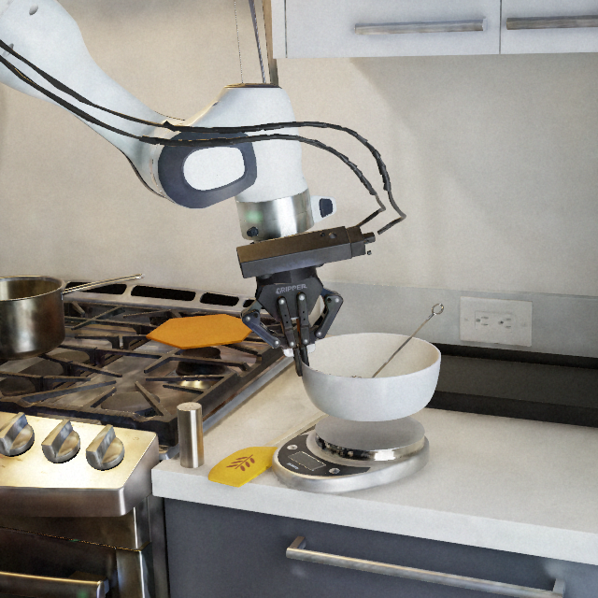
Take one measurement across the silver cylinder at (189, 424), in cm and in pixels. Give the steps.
Physical size ≈ 8.5 cm
Opposite edges: (188, 401), (192, 468)
Size in pixels = sqrt((192 - 188)^2 + (468 - 401)^2) = 67 px
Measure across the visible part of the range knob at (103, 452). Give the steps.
Physical size ≈ 5.1 cm
Opposite edges: (90, 466), (118, 438)
Size in pixels = sqrt((118 - 90)^2 + (466 - 438)^2) = 40 px
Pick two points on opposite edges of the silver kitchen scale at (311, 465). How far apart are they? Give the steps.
Physical size ≈ 19.6 cm
Opposite edges: (274, 455), (429, 455)
Size in pixels = 429 - 274 = 155 px
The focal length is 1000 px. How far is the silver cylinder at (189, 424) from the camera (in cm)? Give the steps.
Depth = focal length * physical size / size in pixels = 1000 * 8.5 / 67 = 126.9 cm
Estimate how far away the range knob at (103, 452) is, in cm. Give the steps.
Depth = focal length * physical size / size in pixels = 1000 * 5.1 / 40 = 127.5 cm
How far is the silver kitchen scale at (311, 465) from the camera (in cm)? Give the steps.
Depth = focal length * physical size / size in pixels = 1000 * 19.6 / 155 = 126.5 cm
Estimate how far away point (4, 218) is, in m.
2.086
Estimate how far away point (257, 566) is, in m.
1.296
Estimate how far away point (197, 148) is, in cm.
109.9
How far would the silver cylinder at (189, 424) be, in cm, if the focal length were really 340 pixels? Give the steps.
Depth = focal length * physical size / size in pixels = 340 * 8.5 / 67 = 43.1 cm
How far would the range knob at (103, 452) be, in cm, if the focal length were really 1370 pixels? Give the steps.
Depth = focal length * physical size / size in pixels = 1370 * 5.1 / 40 = 174.7 cm
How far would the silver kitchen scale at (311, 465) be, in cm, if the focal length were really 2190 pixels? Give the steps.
Depth = focal length * physical size / size in pixels = 2190 * 19.6 / 155 = 276.9 cm
